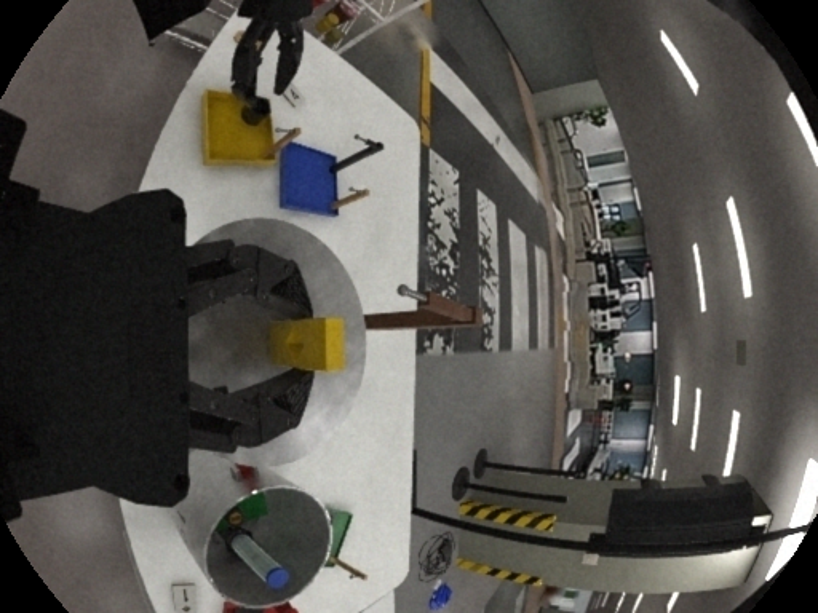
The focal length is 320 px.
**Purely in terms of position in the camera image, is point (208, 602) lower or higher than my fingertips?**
Lower.

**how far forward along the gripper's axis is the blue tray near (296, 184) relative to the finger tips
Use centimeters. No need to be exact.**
Approx. 22 cm.

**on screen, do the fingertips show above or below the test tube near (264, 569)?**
Above.

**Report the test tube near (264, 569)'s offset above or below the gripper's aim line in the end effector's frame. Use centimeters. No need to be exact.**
Down by 26 cm.

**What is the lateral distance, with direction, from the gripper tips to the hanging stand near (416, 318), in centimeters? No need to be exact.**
Right by 5 cm.

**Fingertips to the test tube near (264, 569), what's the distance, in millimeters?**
Approx. 278 mm.

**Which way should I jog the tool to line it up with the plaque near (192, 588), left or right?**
Left.

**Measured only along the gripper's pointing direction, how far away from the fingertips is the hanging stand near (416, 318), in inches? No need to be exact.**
Approx. 8 in.

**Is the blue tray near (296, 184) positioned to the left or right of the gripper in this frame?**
Left.

